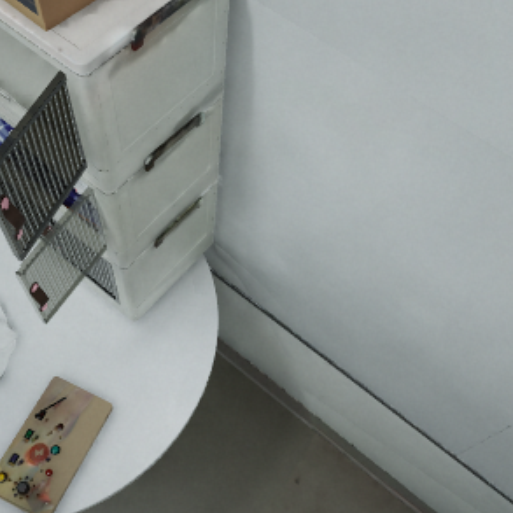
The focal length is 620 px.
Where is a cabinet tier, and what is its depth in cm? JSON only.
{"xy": [163, 69], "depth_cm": 91.6}
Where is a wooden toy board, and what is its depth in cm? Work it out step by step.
Pixel: (83, 414)
Edges: (19, 430), (80, 465)
Apparent size = sqrt((80 - 19)**2 + (465 - 430)**2) = 70 px
Actual size ~ 15.0 cm
Distance from the camera = focal length * actual size / apparent size = 620 * 15.0 / 70 = 132.9 cm
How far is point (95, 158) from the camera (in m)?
0.931
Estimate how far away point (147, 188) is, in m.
1.108
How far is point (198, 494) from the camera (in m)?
2.005
